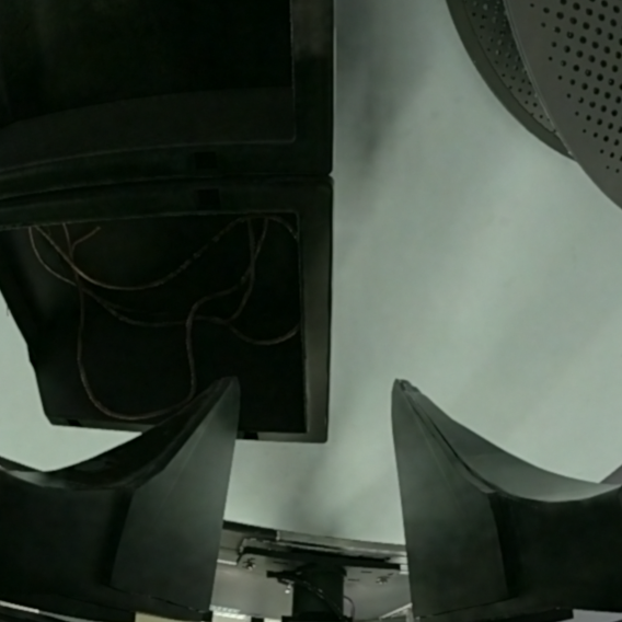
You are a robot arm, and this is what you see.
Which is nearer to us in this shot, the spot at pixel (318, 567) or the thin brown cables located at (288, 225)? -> thin brown cables located at (288, 225)
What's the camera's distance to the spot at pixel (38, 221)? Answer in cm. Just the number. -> 12.1
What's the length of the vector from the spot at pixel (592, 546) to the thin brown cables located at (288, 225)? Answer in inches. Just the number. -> 6.9
